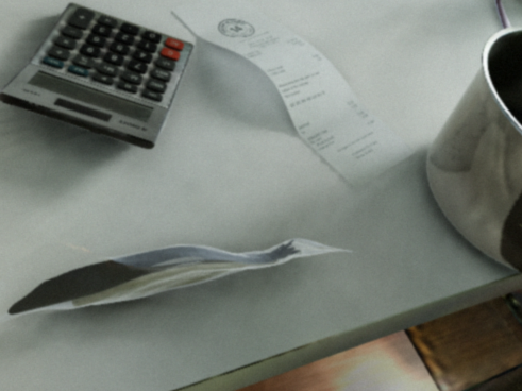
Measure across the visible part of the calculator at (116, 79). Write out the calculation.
Physical size: about 10.2 cm
Opposite edges: (35, 51), (174, 99)
Size in pixels = sqrt((174 - 35)^2 + (99 - 51)^2) = 147 px
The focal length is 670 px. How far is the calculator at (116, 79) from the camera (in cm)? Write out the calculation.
Depth = focal length * physical size / size in pixels = 670 * 10.2 / 147 = 46.5 cm
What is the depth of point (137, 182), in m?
0.438
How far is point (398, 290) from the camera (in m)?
0.440
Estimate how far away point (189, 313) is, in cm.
38.6
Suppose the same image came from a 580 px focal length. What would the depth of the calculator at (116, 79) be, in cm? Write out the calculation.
Depth = focal length * physical size / size in pixels = 580 * 10.2 / 147 = 40.2 cm
